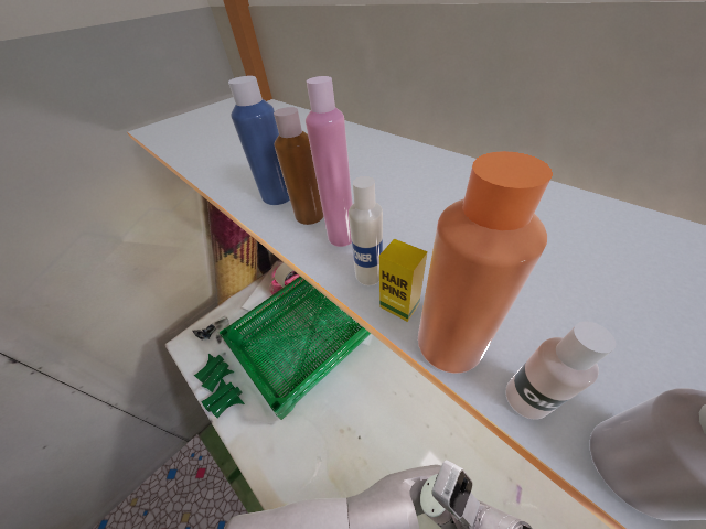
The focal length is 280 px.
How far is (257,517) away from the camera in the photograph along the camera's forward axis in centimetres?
43.1

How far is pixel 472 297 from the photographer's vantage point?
14.0 centimetres

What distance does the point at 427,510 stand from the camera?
0.429 meters

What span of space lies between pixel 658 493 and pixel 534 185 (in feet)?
0.517

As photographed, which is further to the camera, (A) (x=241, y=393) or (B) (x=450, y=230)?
(A) (x=241, y=393)

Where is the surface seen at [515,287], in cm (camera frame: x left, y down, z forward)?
(-7.8, 1.1, 13.4)

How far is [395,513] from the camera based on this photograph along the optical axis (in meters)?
0.422

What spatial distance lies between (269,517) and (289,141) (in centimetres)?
53.0

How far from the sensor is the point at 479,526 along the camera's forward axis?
37.6cm

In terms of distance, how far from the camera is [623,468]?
0.473 feet

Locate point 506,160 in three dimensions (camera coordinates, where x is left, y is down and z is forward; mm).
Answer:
(-65, -44, 119)

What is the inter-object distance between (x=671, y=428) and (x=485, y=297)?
0.094m

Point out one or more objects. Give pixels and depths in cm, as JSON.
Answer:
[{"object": "white container", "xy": [366, 273], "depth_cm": 25.5}, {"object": "small bottle", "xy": [549, 382], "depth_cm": 14.8}, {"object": "grey container", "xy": [672, 468], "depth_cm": 12.1}, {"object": "orange bottle", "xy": [463, 272], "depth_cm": 13.2}, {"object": "yellow box", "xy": [402, 266], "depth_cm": 19.6}, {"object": "pink bottle", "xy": [337, 215], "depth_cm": 27.7}]

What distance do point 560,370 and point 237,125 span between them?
34.5 cm

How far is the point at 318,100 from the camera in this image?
20.8cm

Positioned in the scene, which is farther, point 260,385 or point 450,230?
point 260,385

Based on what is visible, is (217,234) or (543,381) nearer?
(543,381)

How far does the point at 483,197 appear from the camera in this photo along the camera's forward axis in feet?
0.375
